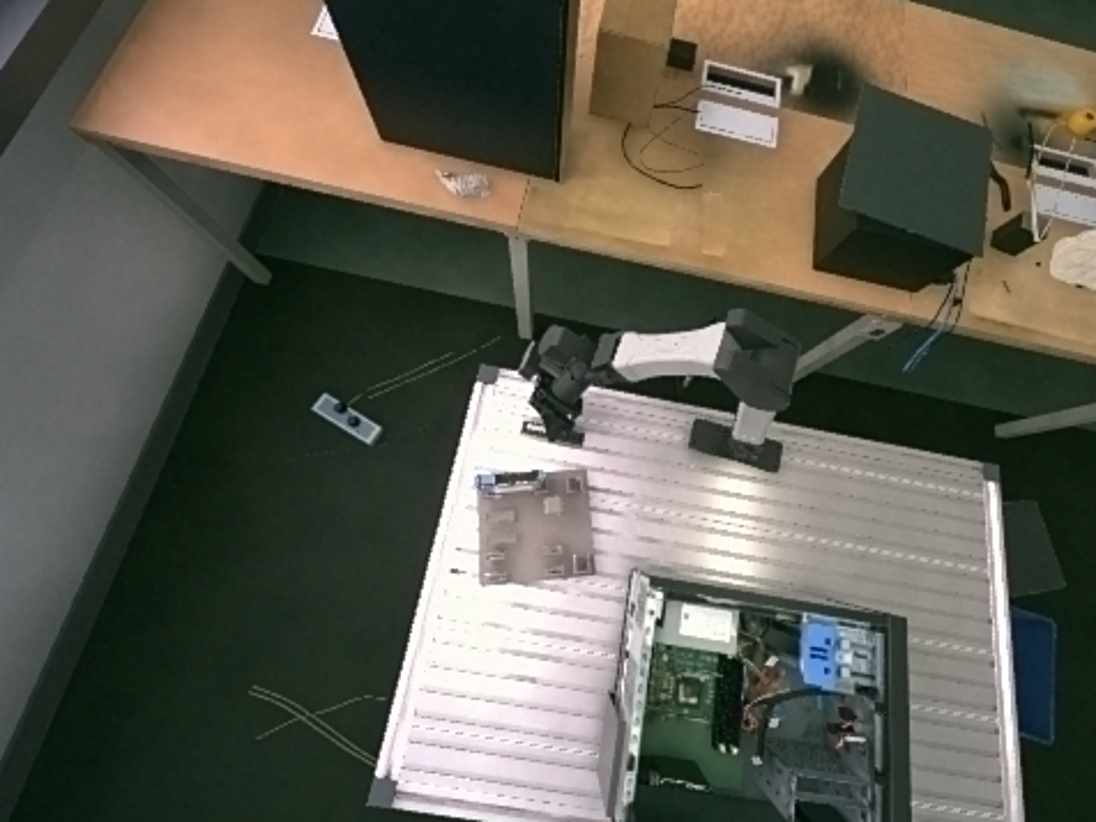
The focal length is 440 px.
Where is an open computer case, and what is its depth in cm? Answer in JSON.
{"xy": [657, 779], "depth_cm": 68.9}
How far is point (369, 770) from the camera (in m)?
1.417
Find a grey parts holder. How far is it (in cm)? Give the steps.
Pixel: (537, 544)
Opposite edges: (479, 532), (591, 522)
Size in pixels = sqrt((591 - 479)^2 + (532 - 522)^2) = 112 px
True size ≈ 22.0 cm
Distance = focal length * true size / size in pixels = 440 * 22.0 / 112 = 86.4 cm
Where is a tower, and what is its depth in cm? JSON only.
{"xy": [482, 21], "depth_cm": 81.2}
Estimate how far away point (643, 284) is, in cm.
197.2
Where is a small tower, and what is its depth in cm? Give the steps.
Pixel: (892, 261)
Opposite edges: (815, 186), (923, 290)
Size in pixels = sqrt((923 - 815)^2 + (290 - 186)^2) = 150 px
True size ≈ 40.2 cm
Distance = focal length * true size / size in pixels = 440 * 40.2 / 150 = 117.9 cm
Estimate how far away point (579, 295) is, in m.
1.921
